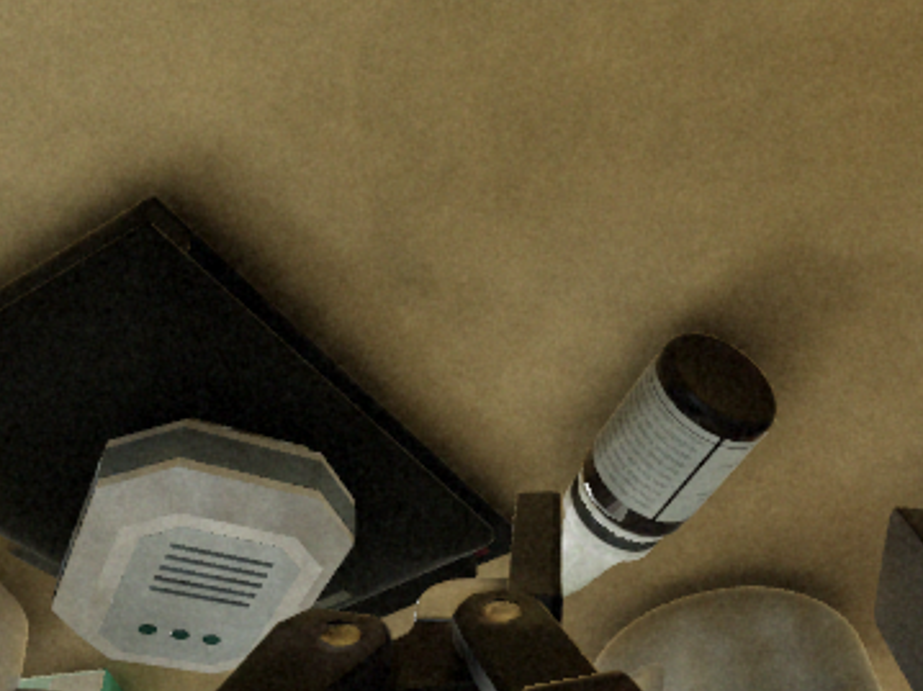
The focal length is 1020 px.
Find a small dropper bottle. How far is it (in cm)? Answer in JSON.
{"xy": [623, 468], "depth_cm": 20.1}
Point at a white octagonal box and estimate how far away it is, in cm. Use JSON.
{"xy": [217, 568], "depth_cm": 18.1}
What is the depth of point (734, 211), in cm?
18.3
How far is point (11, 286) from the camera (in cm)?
16.6
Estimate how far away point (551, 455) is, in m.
0.23
